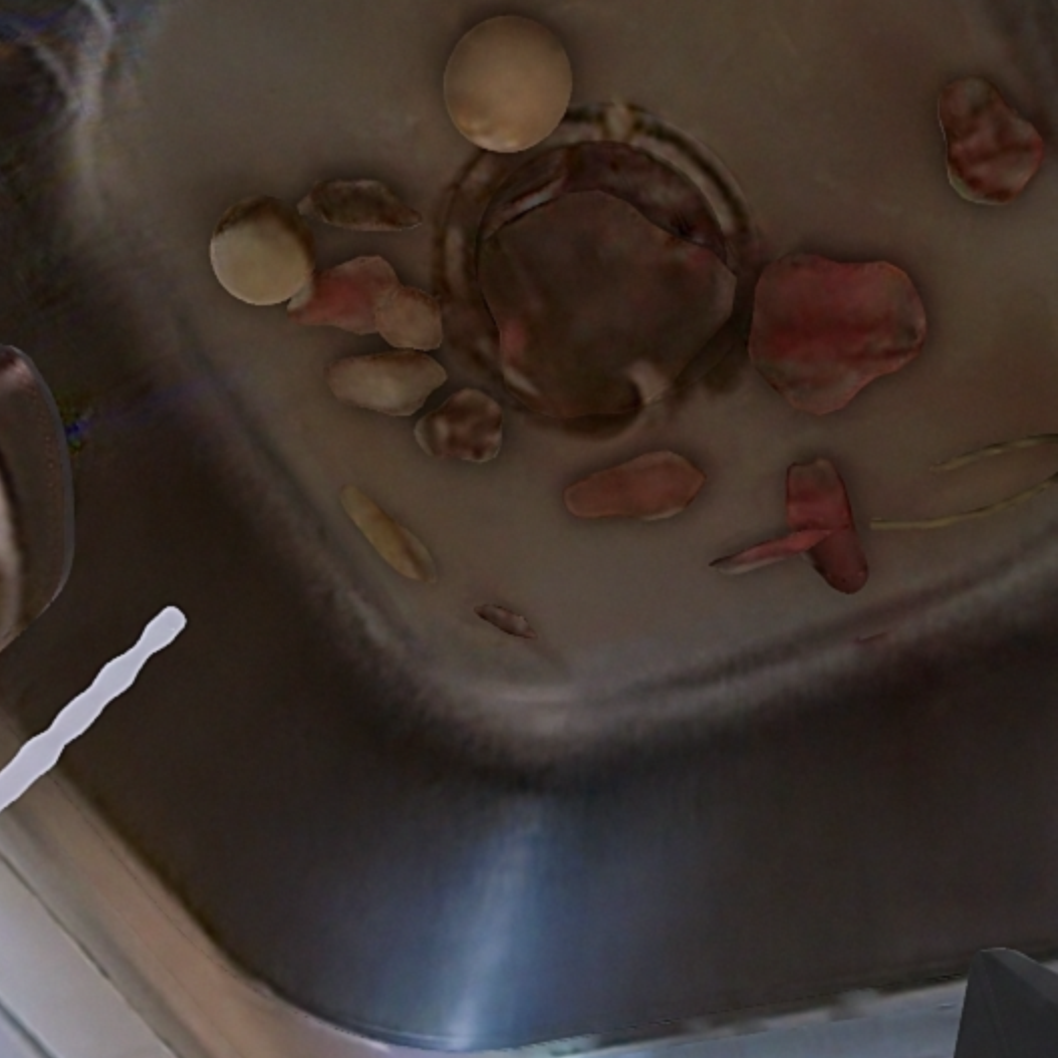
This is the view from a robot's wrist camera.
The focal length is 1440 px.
the food scrap at pixel (633,286) width (m)	0.08
the egg shell at pixel (484,81) width (m)	0.04
physical length of the reddish food scrap at pixel (669,478) (m)	0.05
depth reading for the egg shell at pixel (484,81) (m)	0.46
distance from the food scrap at pixel (633,286) to the egg shell at pixel (484,81) (m)	0.09
camera range to the reddish food scrap at pixel (669,478) (m)	0.54
